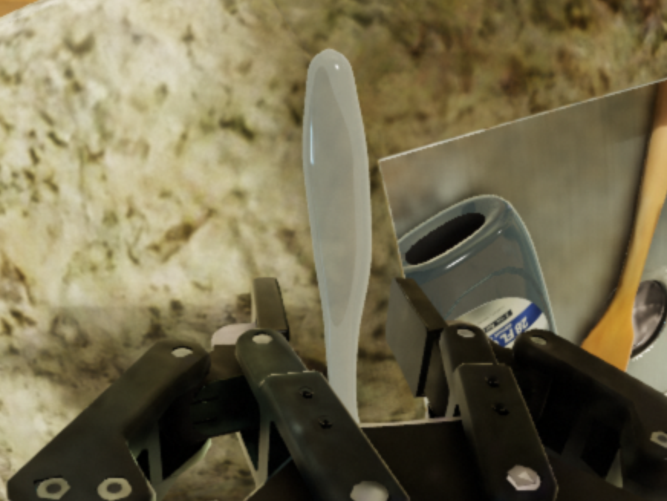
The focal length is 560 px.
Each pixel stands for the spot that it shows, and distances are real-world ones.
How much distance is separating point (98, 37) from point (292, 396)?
13.4 centimetres

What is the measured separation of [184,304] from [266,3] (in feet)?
0.372

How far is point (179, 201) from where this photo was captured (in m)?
0.189

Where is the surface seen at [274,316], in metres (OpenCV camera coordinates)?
(-0.015, 0.017, 0.142)

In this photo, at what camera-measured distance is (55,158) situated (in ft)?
0.569

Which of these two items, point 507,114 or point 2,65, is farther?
point 507,114

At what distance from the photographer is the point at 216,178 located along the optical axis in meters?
0.189

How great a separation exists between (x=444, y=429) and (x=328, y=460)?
0.031 m

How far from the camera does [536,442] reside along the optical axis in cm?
8.8

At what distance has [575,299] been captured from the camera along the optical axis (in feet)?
1.482

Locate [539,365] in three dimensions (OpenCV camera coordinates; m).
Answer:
(0.050, 0.027, 0.126)

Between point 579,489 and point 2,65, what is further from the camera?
point 2,65

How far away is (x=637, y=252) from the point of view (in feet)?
1.412

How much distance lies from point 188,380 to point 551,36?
177 millimetres

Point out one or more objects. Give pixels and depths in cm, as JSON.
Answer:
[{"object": "wooden spatula", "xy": [660, 157], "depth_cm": 39.9}]

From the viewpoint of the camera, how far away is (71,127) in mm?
171

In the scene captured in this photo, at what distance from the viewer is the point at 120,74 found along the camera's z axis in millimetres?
168
